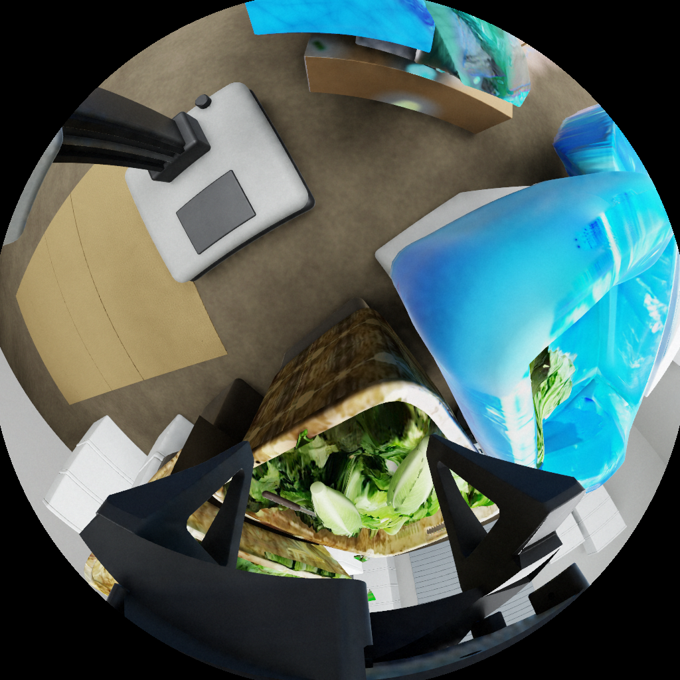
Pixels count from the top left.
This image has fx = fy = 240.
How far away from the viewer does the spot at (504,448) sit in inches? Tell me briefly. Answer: Depth: 9.1 inches.
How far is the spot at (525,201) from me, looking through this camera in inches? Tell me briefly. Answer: About 8.2 inches from the camera.
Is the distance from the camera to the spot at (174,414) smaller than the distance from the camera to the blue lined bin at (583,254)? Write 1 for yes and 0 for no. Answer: 0
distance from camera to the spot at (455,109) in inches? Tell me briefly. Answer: About 17.3 inches from the camera.
